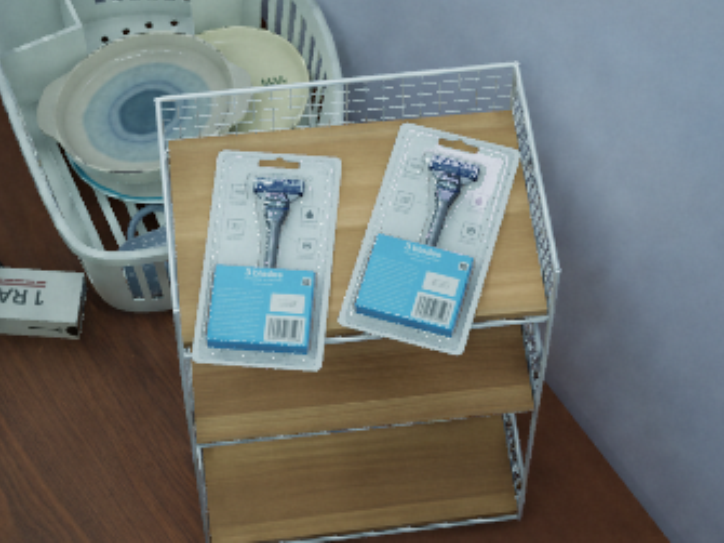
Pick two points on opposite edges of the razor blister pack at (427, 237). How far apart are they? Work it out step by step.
Real size ~ 10.5 cm
Endpoints: (369, 220), (492, 256)
Apparent size = sqrt((492 - 369)**2 + (256 - 220)**2) = 128 px
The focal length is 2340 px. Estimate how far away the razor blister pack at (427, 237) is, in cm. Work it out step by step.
Depth = focal length * real size / apparent size = 2340 * 10.5 / 128 = 192.0 cm
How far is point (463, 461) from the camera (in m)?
2.238
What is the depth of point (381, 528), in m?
2.208
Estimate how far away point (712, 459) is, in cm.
201.0
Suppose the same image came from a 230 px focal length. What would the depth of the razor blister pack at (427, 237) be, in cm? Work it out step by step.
Depth = focal length * real size / apparent size = 230 * 10.5 / 128 = 18.9 cm
